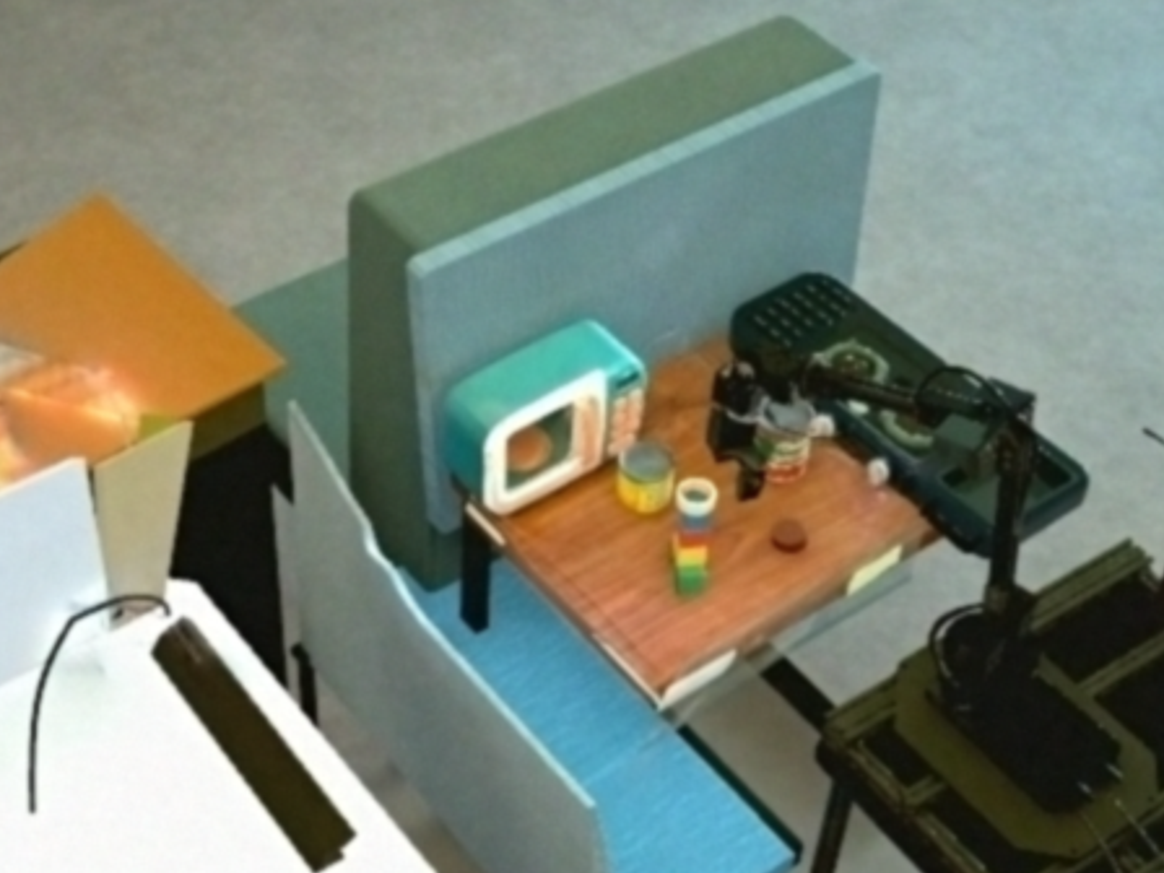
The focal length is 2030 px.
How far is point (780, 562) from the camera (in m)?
2.294
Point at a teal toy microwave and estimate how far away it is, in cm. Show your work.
Location: (526, 453)
Edges: (447, 467), (641, 364)
Size in pixels = sqrt((641 - 447)^2 + (467 - 364)^2) = 220 px
True size: about 25.1 cm
Distance from the camera = focal length * true size / size in pixels = 2030 * 25.1 / 220 = 231.6 cm
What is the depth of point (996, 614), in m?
2.020
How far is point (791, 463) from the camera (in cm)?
236.1
